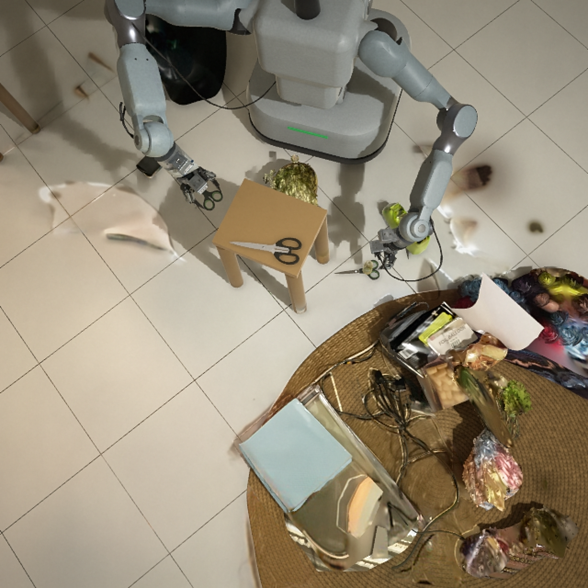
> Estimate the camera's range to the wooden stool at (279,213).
1.81 m.
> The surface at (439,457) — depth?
2.01 m.
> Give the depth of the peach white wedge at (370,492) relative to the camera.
1.91 m.
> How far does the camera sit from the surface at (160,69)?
2.29 m.
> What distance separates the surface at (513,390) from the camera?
1.86 m.
